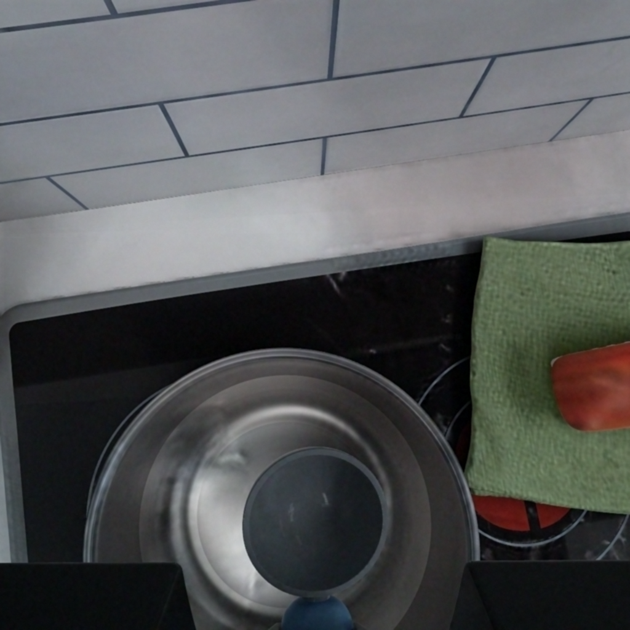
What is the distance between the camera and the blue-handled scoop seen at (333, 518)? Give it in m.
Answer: Around 0.150 metres.
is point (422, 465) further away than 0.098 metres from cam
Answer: Yes.
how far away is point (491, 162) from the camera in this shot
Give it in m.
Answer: Around 0.235 metres.
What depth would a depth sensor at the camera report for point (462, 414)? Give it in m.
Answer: Around 0.217 metres.
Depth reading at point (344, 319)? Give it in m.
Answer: Around 0.221 metres.
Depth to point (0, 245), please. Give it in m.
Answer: Around 0.226 metres.
